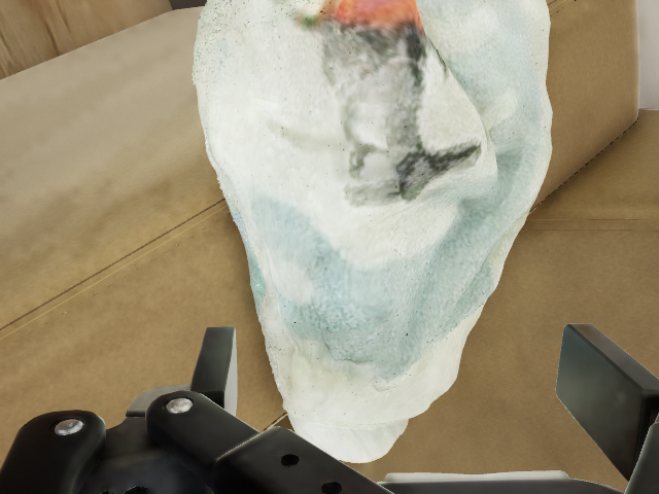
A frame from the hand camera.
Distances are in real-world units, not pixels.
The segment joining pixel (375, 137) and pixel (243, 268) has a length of 2.9in.
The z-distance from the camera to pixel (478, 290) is 9.8in.
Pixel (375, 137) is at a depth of 7.2in.
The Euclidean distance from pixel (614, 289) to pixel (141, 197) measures 9.7in.
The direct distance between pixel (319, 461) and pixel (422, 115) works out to 4.6in.
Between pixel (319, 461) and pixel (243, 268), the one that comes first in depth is pixel (319, 461).
